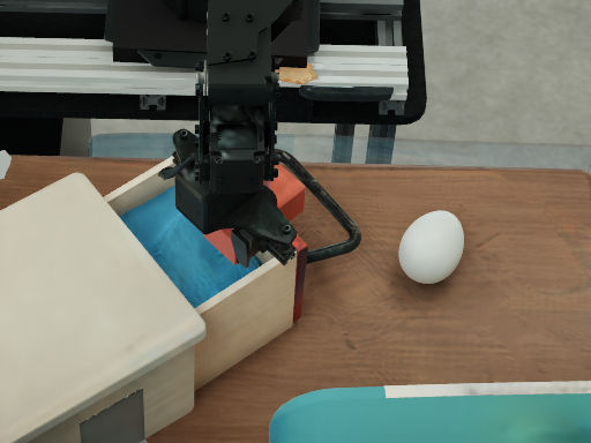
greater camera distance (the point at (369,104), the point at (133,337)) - The point at (369,104).
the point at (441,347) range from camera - 1.23 metres.
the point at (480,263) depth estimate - 1.28 metres.
